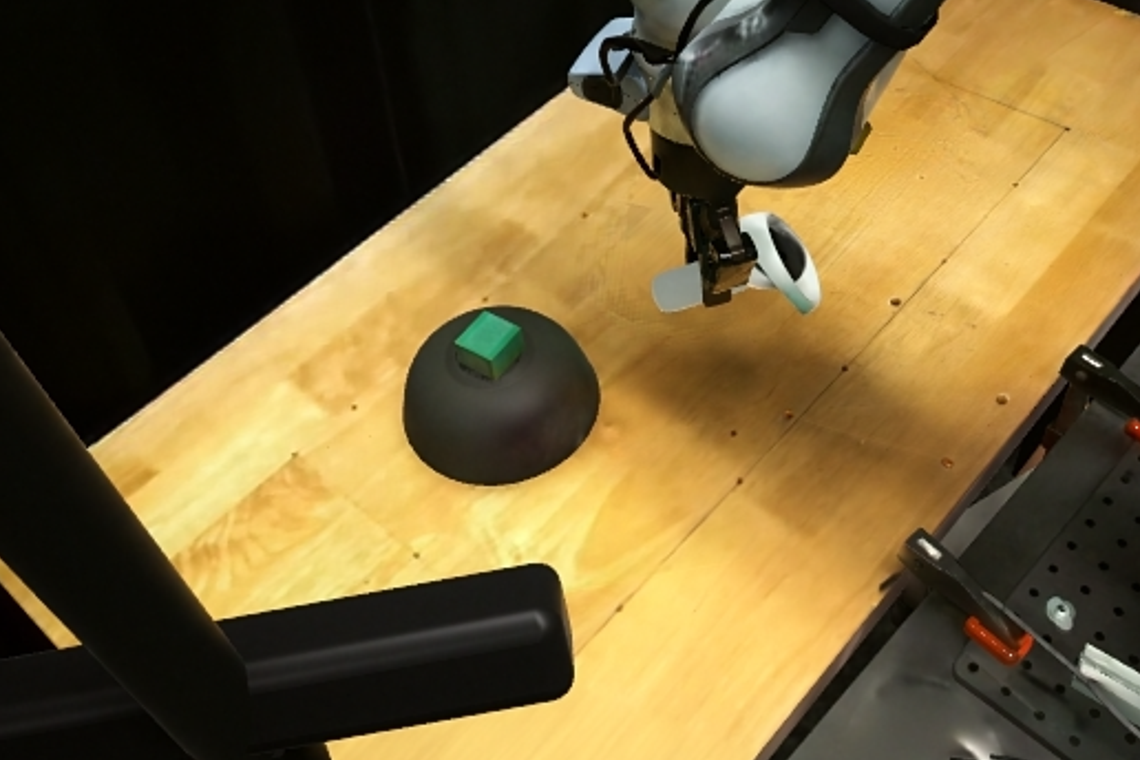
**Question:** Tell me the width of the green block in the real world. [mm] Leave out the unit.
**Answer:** 42

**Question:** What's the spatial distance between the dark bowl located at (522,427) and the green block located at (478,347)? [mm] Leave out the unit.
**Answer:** 71

